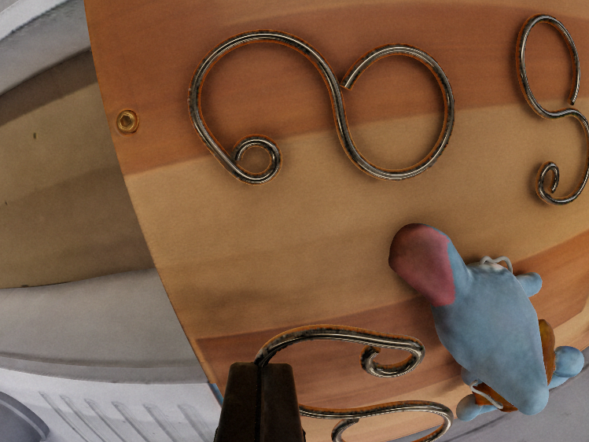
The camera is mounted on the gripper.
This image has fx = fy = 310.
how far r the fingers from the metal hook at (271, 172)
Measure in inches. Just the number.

2.1

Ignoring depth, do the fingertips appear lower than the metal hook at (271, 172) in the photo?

yes

